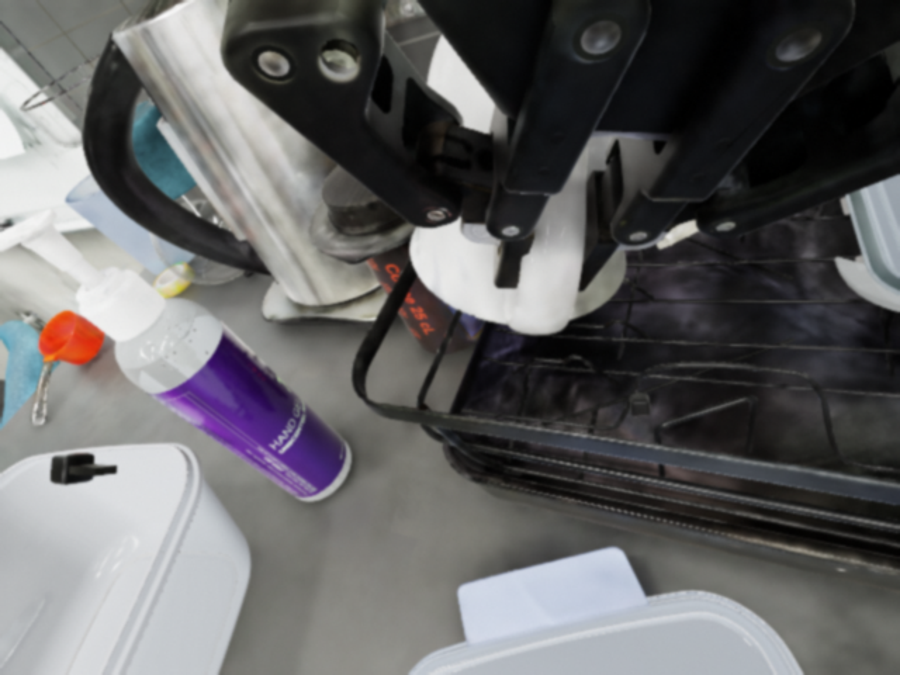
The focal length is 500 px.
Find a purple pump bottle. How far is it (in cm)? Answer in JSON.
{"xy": [298, 460], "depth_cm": 28.8}
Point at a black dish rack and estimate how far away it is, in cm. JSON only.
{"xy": [873, 491], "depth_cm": 11.7}
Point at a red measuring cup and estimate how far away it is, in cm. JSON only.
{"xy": [75, 336], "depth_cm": 51.8}
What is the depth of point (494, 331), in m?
0.300
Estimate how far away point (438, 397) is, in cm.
34.0
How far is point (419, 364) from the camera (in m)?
0.365
